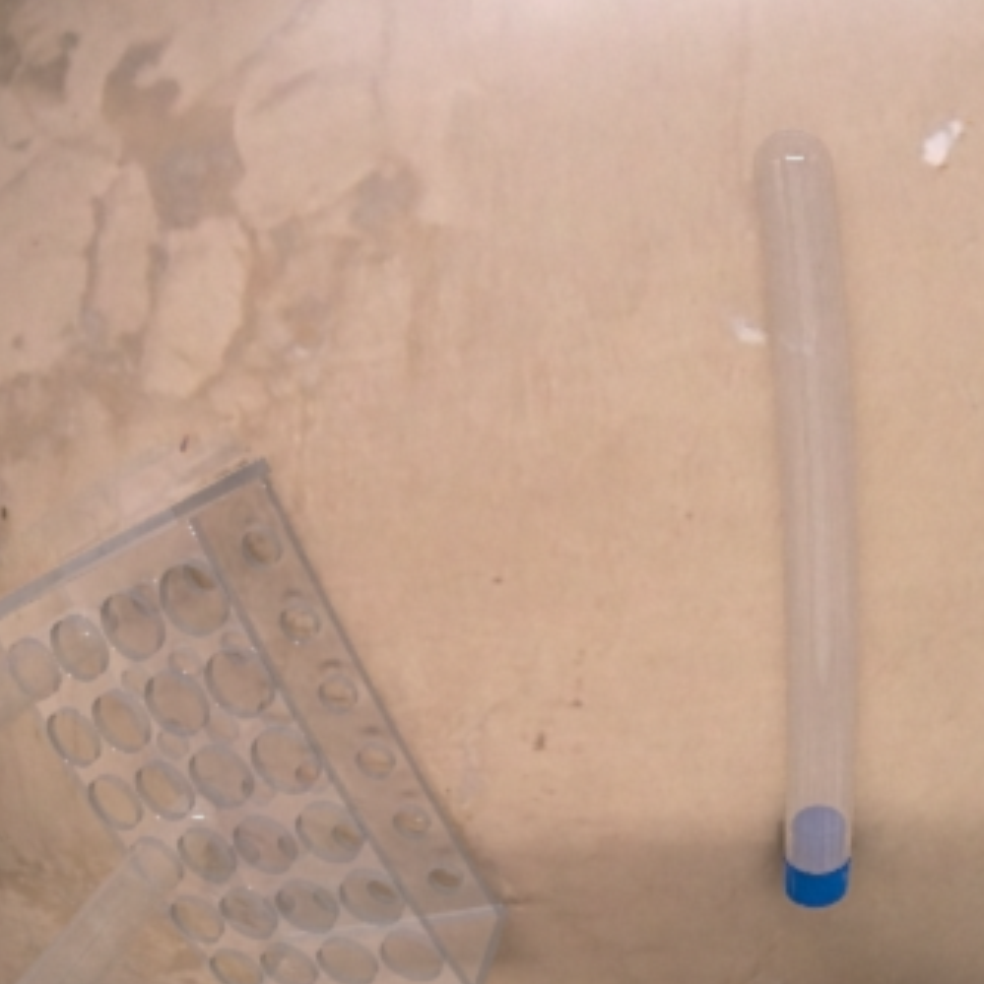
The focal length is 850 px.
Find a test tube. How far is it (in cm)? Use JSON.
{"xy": [820, 456], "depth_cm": 14.1}
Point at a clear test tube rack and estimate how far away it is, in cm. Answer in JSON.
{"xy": [382, 976], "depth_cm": 18.4}
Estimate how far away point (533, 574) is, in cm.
17.5
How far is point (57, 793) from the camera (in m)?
0.233
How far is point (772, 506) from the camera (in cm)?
16.1
